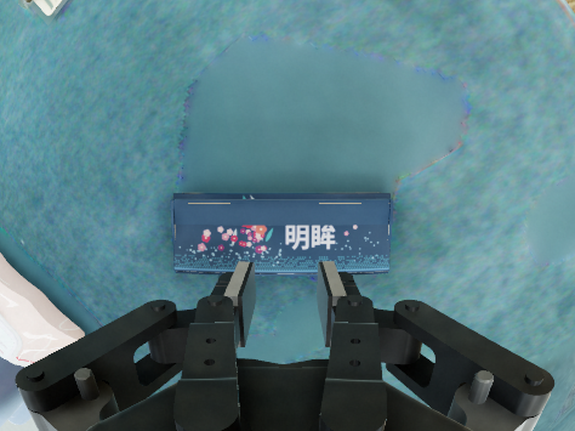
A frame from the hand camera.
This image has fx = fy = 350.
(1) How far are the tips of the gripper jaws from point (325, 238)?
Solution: about 9.1 centimetres
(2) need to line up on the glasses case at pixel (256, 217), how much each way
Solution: left by 2.1 centimetres, up by 0.9 centimetres
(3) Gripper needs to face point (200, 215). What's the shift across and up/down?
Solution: left by 5.9 centimetres, up by 1.0 centimetres
